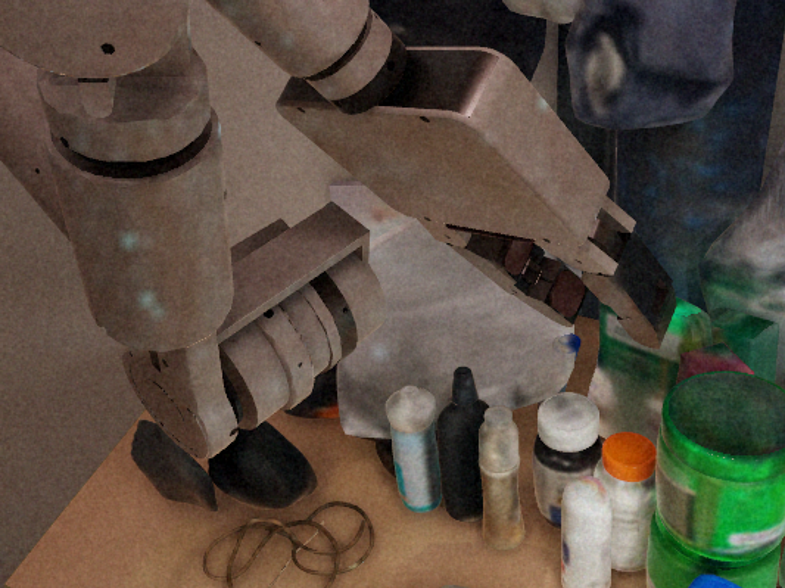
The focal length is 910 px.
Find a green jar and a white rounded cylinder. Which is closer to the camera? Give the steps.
Green jar: at (737, 431), depth ≈ 58.0 cm
White rounded cylinder: at (579, 556), depth ≈ 66.6 cm
Comparison: 58.0 < 66.6
Closer: green jar
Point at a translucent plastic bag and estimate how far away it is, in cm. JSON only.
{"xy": [782, 249], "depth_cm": 77.1}
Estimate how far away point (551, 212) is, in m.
0.47
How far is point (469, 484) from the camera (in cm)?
74.0
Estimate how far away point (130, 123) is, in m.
0.35
